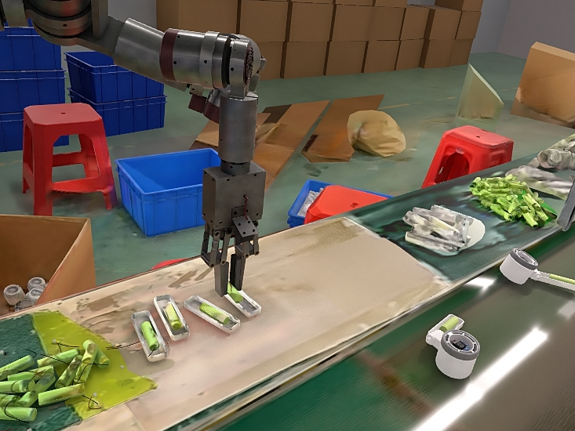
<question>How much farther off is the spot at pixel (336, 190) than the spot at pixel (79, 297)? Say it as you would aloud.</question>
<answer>one thousand one hundred twenty-three millimetres</answer>
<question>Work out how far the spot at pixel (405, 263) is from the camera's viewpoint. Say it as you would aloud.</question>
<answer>one thousand twenty-eight millimetres</answer>
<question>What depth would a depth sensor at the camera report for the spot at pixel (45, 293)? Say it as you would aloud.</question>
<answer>one thousand four hundred eighty millimetres</answer>
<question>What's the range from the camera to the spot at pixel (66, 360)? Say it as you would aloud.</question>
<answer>seven hundred ten millimetres</answer>
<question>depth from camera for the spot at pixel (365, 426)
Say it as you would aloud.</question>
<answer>six hundred seventy-eight millimetres</answer>
